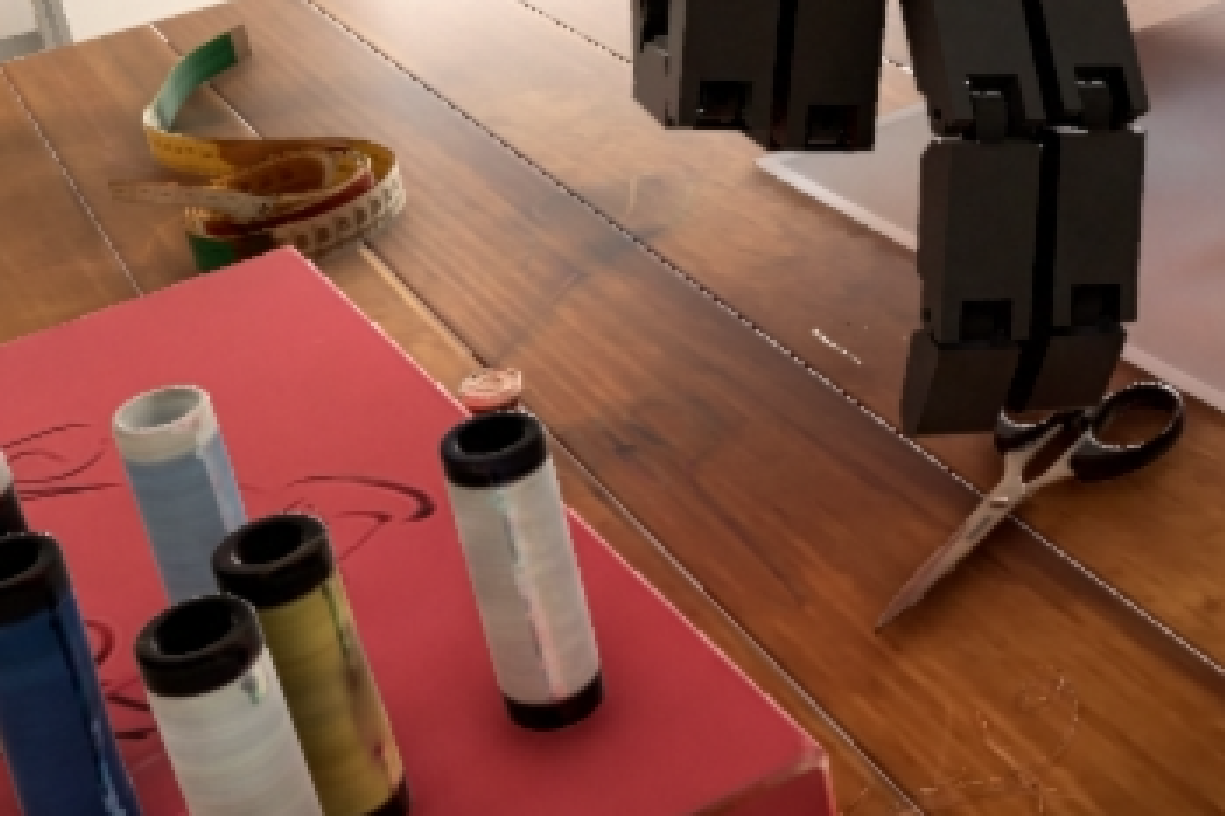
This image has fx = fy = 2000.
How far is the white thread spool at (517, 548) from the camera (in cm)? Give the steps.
Actual span ≈ 5.8 cm
Edge pixels: (484, 414), (563, 728)
Span in the image = √((563 − 484)² + (728 − 414)²) = 324 px
Distance from the camera = focal length × actual span / span in the image = 2000 × 5.8 / 324 = 35.8 cm
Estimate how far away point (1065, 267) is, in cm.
51.5
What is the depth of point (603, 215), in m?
0.850
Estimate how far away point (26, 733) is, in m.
0.326
